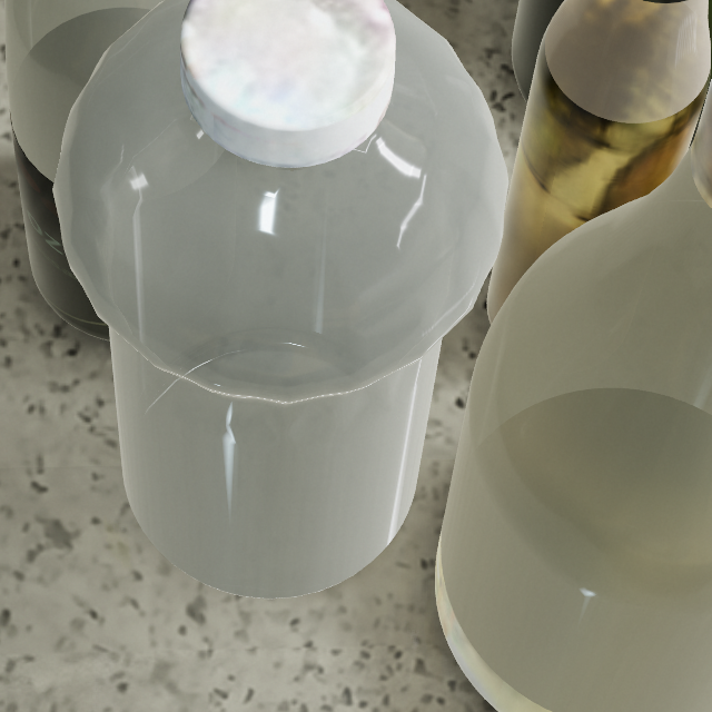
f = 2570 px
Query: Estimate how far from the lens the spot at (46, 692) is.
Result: About 0.637 meters.
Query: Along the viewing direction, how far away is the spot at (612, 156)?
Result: About 0.572 meters.
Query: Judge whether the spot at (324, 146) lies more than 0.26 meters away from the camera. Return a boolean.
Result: True
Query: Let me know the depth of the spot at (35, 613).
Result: About 0.646 meters.
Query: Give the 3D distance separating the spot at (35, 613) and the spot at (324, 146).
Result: About 0.212 meters.
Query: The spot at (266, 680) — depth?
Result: About 0.641 meters.
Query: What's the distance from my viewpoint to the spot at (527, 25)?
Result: About 0.686 meters.
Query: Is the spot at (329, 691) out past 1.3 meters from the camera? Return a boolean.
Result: False
